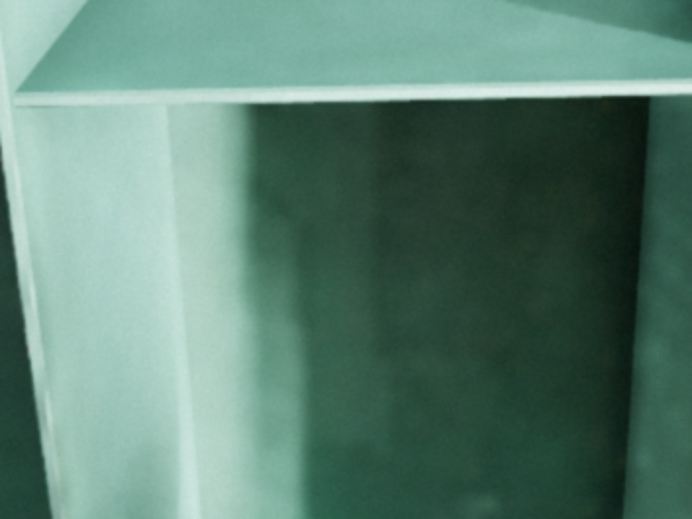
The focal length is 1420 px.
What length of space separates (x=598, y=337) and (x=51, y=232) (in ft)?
0.30

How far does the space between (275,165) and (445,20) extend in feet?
0.20

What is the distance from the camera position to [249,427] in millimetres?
185

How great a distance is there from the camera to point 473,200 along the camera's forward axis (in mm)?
173

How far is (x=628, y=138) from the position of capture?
0.558 feet

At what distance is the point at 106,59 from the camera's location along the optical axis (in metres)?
0.11

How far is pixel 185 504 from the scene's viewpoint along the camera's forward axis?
0.18m

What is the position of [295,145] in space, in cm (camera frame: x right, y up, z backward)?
(-0.6, 1.4, -17.1)

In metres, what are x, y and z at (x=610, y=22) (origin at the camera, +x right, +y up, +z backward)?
(0.021, 0.019, -0.113)

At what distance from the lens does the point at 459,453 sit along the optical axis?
18.7 cm

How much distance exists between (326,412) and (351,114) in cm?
4.0

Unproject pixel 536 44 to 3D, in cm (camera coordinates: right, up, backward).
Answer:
(1.4, 1.6, -10.8)

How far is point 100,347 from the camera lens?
126mm

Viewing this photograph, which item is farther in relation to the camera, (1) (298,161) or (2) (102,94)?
(1) (298,161)

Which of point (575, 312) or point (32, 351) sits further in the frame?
point (575, 312)

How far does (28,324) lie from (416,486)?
0.10 metres

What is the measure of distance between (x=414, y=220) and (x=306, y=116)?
18 millimetres

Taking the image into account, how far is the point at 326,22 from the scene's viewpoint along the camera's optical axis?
0.12m

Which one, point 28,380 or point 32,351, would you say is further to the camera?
point 28,380

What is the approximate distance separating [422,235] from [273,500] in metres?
0.04

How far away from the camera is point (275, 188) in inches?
6.80
